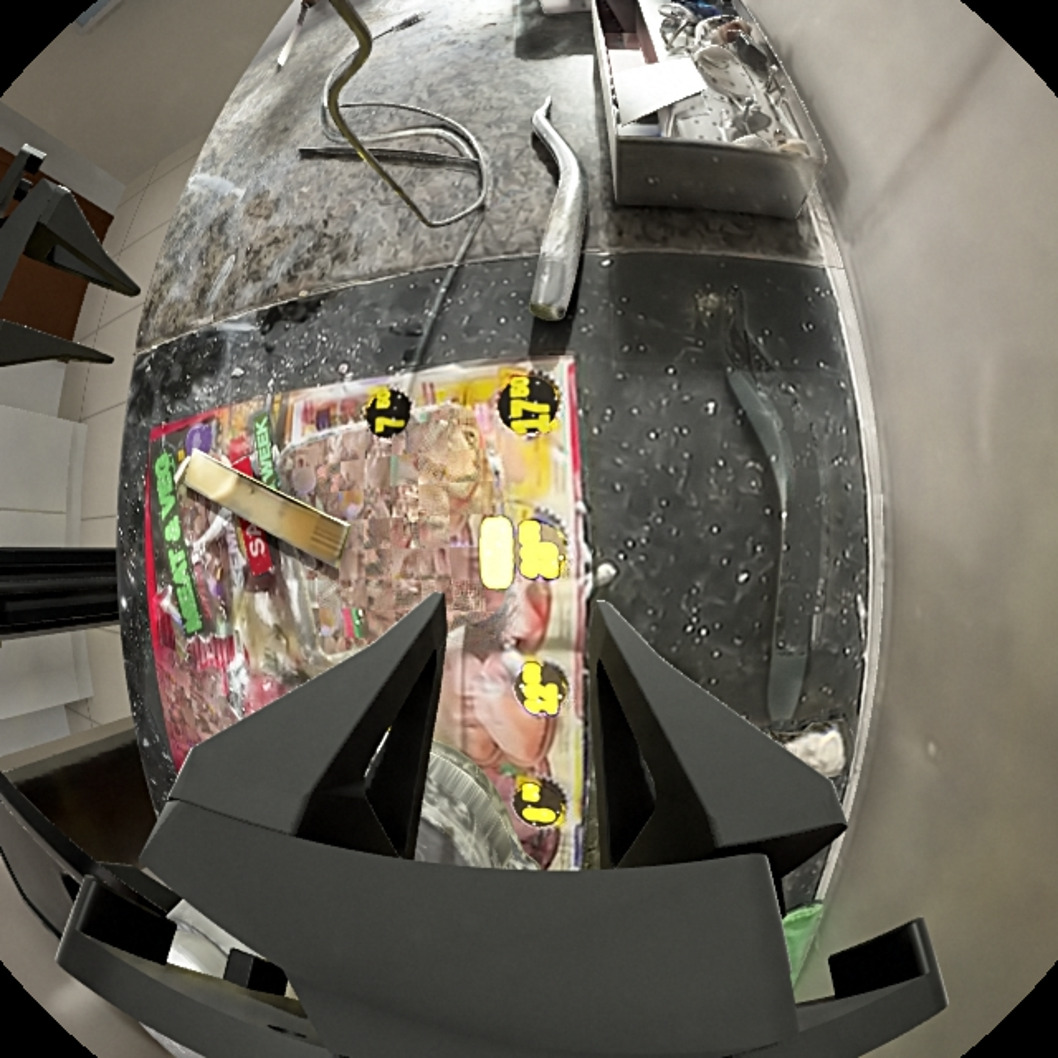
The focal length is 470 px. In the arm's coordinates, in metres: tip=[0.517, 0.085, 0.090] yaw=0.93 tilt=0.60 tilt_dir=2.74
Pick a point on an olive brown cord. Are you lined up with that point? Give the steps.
Olive brown cord: at (336, 116)
Where the gripper would land if lowered straight down: (552, 585)
Gap right in the image: about -0.054 m
Gap up in the image: about 0.137 m
Image right, in the arm's axes = (cos(yaw), sin(yaw)) = (cos(0.93), sin(0.93)) = (0.598, 0.802)
Image up, in the arm's axes = (-sin(yaw), cos(yaw)) = (-0.802, 0.598)
Move = gap right * image right + gap up * image up = -0.054 * (0.598, 0.802) + 0.137 * (-0.802, 0.598) = (-0.142, 0.039) m
Goal = tip + move = (0.517, 0.085) + (-0.142, 0.039) = (0.375, 0.124) m
Length of the move = sqrt((-0.142)^2 + 0.039^2) = 0.147 m
Lined up (within 0.02 m)? 0.147 >= 0.02, so no
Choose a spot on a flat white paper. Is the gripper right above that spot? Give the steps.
Flat white paper: at (650, 91)
Where the gripper would land if lowered straight down: (552, 585)
Gap right in the image: about 0.045 m
Gap up in the image: about 0.247 m
Image right, in the arm's axes = (cos(yaw), sin(yaw)) = (cos(0.93), sin(0.93)) = (0.598, 0.802)
Image up, in the arm's axes = (-sin(yaw), cos(yaw)) = (-0.802, 0.598)
Move = gap right * image right + gap up * image up = 0.045 * (0.598, 0.802) + 0.247 * (-0.802, 0.598) = (-0.171, 0.184) m
Goal = tip + move = (0.517, 0.085) + (-0.171, 0.184) = (0.346, 0.269) m
Length of the move = sqrt((-0.171)^2 + 0.184^2) = 0.251 m
Lined up (within 0.02 m)? 0.251 >= 0.02, so no
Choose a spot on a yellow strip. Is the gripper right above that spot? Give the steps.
Yellow strip: at (230, 490)
Where the gripper would land if lowered straight down: (552, 585)
Gap right in the image: about -0.181 m
Gap up in the image: about 0.037 m
Image right, in the arm's axes = (cos(yaw), sin(yaw)) = (cos(0.93), sin(0.93)) = (0.598, 0.802)
Image up, in the arm's axes = (-sin(yaw), cos(yaw)) = (-0.802, 0.598)
Move = gap right * image right + gap up * image up = -0.181 * (0.598, 0.802) + 0.037 * (-0.802, 0.598) = (-0.138, -0.123) m
Goal = tip + move = (0.517, 0.085) + (-0.138, -0.123) = (0.379, -0.038) m
Length of the move = sqrt((-0.138)^2 + (-0.123)^2) = 0.185 m
Lined up (within 0.02 m)? 0.185 >= 0.02, so no
